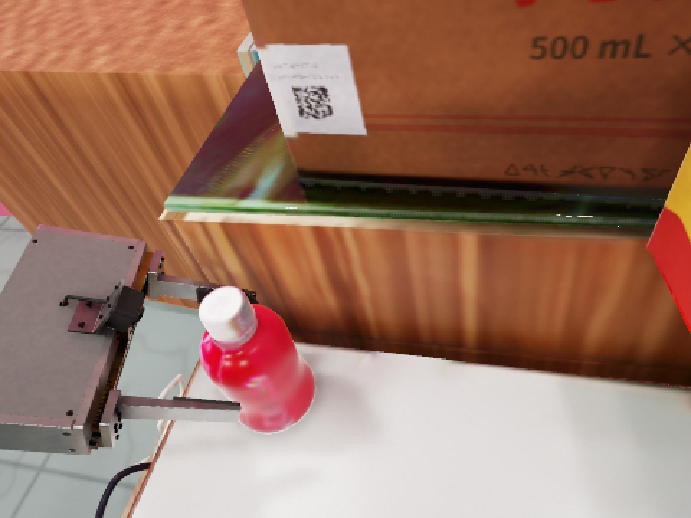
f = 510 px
The extra depth of the red drink bottle located at <275, 379> over the spot at <482, 128> is 2.2 inches.
Between the spot at <274, 318> and the spot at <52, 328>, the distance is 6.0 inches.
The z-distance from the camera to the spot at <343, 38> is 12.5 inches.
The vector from the red drink bottle located at <275, 379> to the spot at <425, 177> has a length of 7.5 inches.
